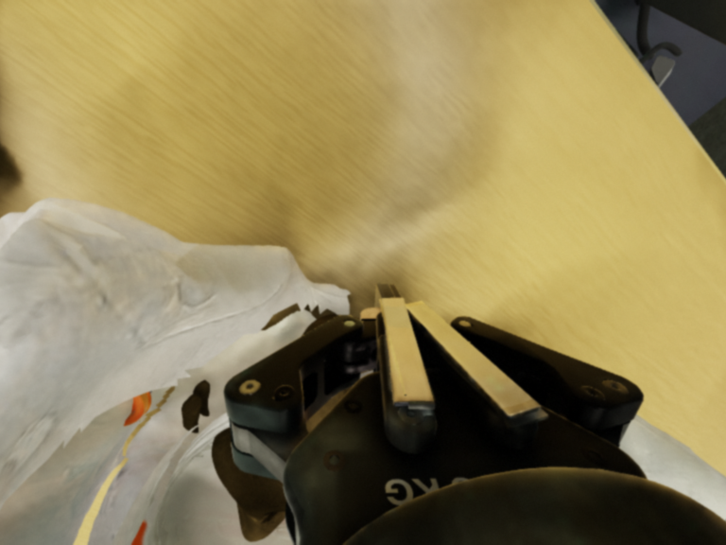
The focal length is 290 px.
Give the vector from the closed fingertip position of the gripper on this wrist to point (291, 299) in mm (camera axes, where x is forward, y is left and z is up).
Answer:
(5, 57, -1)

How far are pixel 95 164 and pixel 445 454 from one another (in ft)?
0.763

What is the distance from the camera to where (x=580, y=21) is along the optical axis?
0.168 m

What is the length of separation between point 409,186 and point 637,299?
21.3cm

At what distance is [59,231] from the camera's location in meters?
0.072

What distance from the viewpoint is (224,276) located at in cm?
13.3

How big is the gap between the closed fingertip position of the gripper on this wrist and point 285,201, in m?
0.090

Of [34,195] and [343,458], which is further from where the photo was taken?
[34,195]

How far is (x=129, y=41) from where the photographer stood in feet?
0.479

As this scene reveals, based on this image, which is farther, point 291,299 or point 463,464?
point 291,299

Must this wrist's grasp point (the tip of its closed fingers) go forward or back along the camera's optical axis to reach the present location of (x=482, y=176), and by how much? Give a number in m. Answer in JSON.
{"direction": "forward", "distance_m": 0.023}

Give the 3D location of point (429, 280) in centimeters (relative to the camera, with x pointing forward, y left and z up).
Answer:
(22.6, -4.8, -0.6)

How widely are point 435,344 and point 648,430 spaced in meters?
0.155

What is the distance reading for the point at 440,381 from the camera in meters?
0.094

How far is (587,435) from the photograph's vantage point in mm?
80

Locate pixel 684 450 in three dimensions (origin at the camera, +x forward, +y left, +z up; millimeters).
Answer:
(160, -160, -90)

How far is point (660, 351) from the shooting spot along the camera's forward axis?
11.05 inches

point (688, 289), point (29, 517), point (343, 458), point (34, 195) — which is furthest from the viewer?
point (688, 289)

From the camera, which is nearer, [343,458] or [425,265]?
[343,458]

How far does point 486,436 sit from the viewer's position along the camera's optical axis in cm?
7.6

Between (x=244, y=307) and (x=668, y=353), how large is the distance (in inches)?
14.25

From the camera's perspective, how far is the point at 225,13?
0.482 feet

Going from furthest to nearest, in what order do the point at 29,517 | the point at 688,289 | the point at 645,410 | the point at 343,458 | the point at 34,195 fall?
the point at 645,410 → the point at 688,289 → the point at 34,195 → the point at 29,517 → the point at 343,458

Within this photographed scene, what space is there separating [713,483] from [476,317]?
13.5 centimetres

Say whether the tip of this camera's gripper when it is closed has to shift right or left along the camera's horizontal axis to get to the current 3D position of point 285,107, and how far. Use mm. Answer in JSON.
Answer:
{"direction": "left", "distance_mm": 57}

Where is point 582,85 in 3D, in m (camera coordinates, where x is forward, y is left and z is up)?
(0.182, -0.126, 0.109)

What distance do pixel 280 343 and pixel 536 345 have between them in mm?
180
